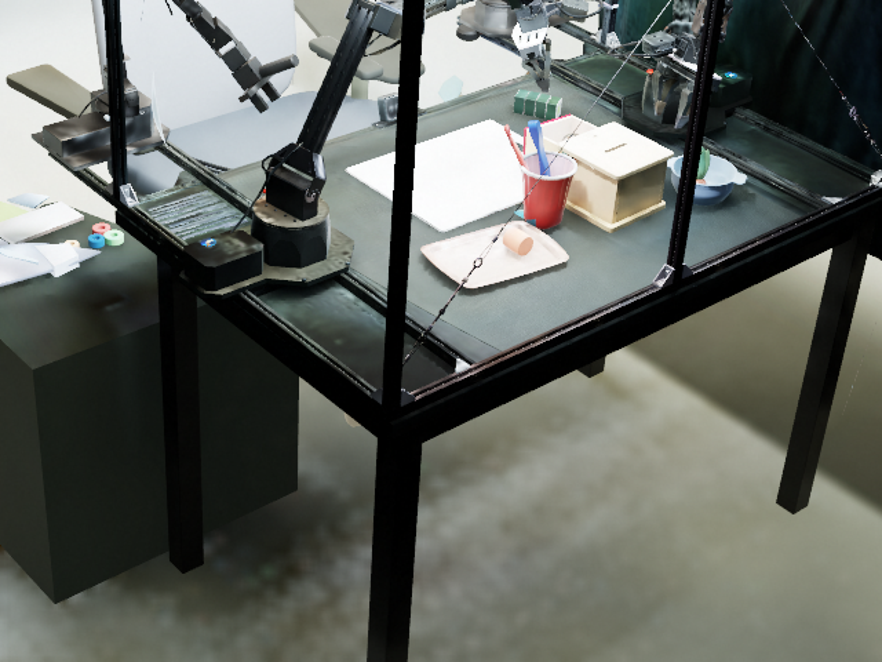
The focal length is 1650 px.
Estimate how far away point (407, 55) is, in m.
2.085
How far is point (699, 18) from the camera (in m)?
2.932
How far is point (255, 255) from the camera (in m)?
2.623
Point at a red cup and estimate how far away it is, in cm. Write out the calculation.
Location: (540, 208)
Endpoints: (522, 192), (570, 187)
Span in pixels = sqrt((570 - 522)^2 + (192 - 187)^2) = 48 px
Real span: about 8.3 cm
Distance = focal length * real span / span in pixels = 1650 * 8.3 / 48 = 285.3 cm
